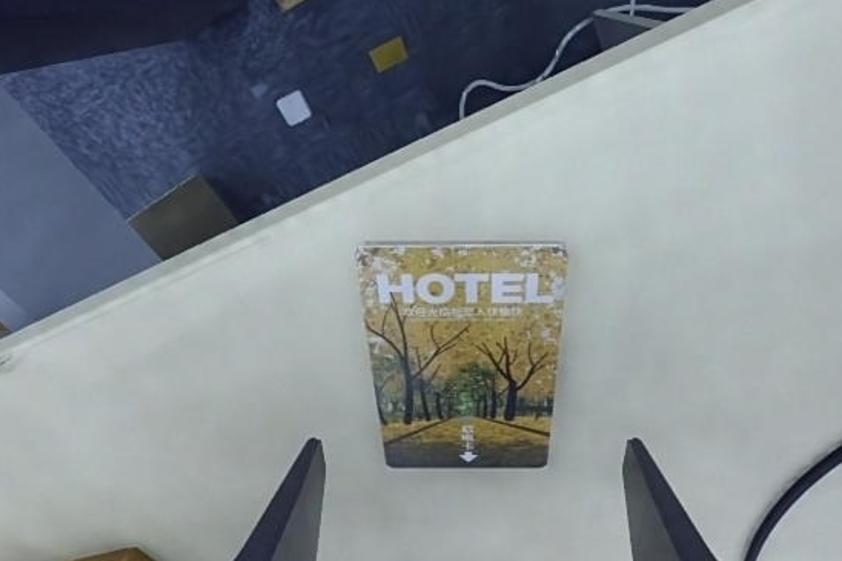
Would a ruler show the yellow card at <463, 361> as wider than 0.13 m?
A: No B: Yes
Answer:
A
